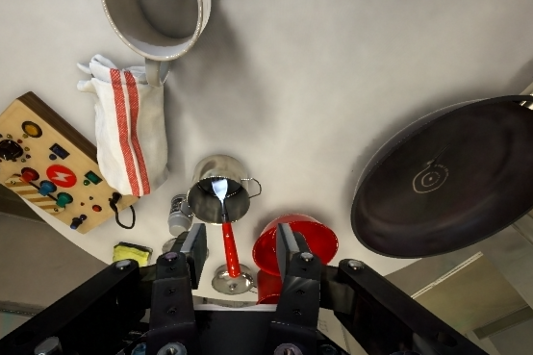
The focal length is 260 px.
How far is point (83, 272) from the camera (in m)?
1.256
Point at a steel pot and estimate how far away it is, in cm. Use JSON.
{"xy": [199, 195], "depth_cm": 44.4}
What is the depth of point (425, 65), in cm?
34.0
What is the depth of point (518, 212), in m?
0.450
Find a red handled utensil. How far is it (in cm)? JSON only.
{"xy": [219, 192], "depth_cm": 41.9}
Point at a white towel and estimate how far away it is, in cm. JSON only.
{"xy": [136, 127], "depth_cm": 31.9}
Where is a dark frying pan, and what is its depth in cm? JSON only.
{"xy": [424, 201], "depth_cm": 49.0}
